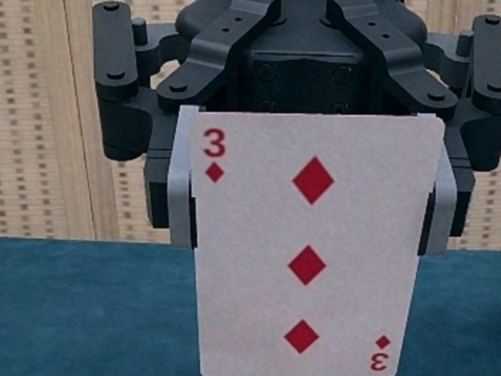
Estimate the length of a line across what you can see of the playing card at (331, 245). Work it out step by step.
Actual size ≈ 5.5 cm
Opposite edges: (197, 245), (418, 245)
Apparent size = 418 − 197 = 221 px
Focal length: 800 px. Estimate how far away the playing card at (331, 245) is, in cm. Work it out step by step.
Depth = focal length × actual size / apparent size = 800 × 5.5 / 221 = 19.9 cm
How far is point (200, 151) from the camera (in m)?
0.18
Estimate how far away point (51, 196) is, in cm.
115.4
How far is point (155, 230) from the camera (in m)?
1.18
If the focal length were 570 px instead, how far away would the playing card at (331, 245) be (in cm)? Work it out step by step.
Depth = focal length × actual size / apparent size = 570 × 5.5 / 221 = 14.2 cm
